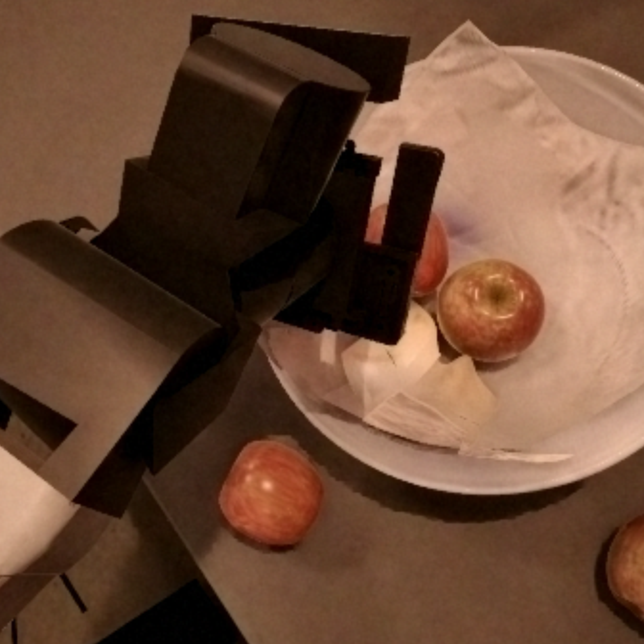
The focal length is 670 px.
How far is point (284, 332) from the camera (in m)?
0.514
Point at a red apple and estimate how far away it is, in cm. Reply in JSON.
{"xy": [290, 493], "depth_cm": 49.0}
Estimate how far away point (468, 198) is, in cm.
55.8
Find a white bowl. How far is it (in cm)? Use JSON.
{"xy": [376, 447], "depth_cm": 47.9}
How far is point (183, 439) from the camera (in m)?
0.203
